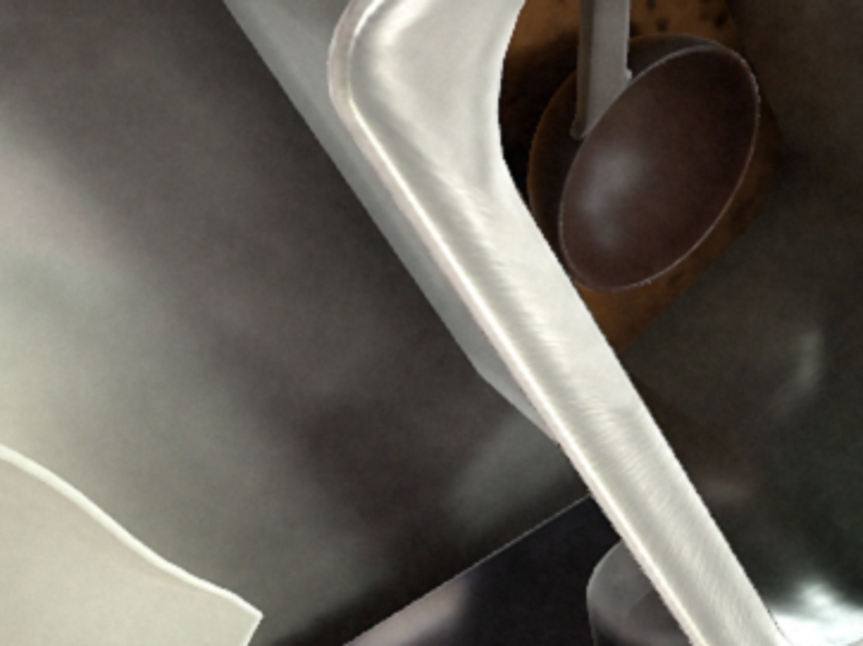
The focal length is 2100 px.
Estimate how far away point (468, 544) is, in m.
0.424
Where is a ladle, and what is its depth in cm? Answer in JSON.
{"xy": [680, 151], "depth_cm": 37.1}
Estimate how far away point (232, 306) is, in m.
0.358
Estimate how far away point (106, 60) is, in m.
0.320
